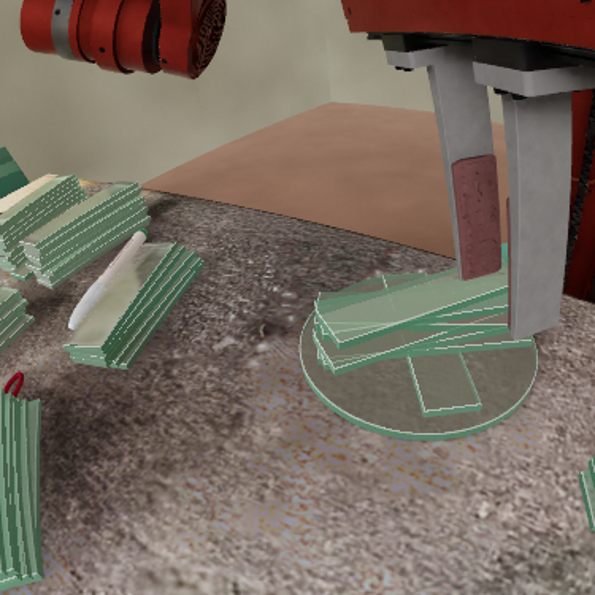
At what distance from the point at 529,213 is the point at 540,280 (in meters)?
0.028

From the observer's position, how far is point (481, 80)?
109mm

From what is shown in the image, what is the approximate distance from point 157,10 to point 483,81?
0.699ft

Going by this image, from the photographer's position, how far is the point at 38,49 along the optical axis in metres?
0.252

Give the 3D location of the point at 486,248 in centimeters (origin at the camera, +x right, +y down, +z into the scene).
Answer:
(8.0, -2.2, 19.0)

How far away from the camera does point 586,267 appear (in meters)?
0.689

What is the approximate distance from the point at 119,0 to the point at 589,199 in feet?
2.244

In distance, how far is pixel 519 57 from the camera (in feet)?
0.290

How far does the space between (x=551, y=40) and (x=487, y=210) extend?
0.371ft

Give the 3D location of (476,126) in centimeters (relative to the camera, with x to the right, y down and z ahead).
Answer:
(6.7, -6.7, 16.3)

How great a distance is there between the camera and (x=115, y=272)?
363 millimetres

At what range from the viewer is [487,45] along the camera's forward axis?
0.323 ft

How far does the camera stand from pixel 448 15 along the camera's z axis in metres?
0.106

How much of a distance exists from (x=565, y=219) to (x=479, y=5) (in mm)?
76

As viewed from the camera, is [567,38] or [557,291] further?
[557,291]

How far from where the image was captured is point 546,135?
0.385 ft

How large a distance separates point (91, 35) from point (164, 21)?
46 mm

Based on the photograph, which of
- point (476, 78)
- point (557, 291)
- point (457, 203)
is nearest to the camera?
point (476, 78)

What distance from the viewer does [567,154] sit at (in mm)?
122

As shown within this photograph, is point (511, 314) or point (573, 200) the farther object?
point (573, 200)

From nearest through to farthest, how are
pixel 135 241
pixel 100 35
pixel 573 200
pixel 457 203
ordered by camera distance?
1. pixel 457 203
2. pixel 100 35
3. pixel 135 241
4. pixel 573 200

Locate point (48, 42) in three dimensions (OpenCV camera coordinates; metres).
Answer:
(-0.157, -0.165, 0.241)

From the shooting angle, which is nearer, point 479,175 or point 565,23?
point 565,23
